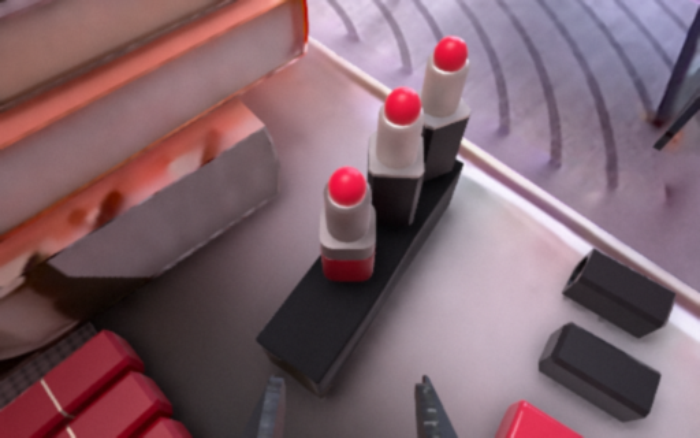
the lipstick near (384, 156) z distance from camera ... 16cm
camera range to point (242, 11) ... 18cm
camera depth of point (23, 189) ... 16cm
